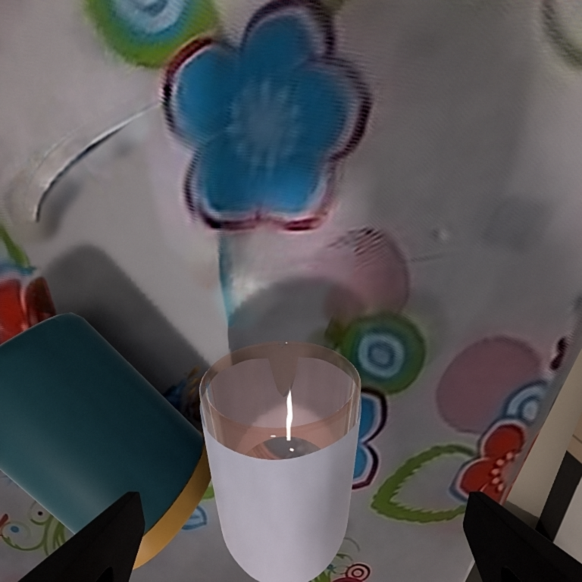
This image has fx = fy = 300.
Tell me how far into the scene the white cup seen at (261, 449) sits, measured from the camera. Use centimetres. 10.2cm
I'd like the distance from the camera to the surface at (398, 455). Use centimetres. 18.9cm
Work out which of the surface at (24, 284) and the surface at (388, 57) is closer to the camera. the surface at (388, 57)
